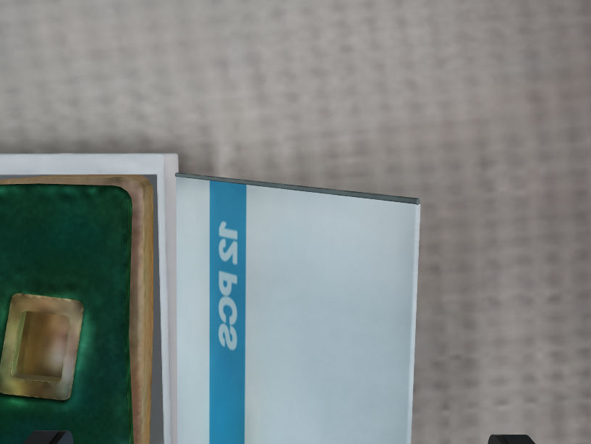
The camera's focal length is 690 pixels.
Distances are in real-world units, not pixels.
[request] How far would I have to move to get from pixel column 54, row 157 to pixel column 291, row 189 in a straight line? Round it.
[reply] approx 9 cm
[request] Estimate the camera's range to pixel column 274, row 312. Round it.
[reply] Estimated at 19 cm.
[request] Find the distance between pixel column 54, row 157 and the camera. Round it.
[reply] Close to 22 cm.
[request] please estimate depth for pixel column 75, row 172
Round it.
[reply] Estimated at 22 cm.
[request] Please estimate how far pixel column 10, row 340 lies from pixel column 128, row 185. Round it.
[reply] Estimated: 7 cm.
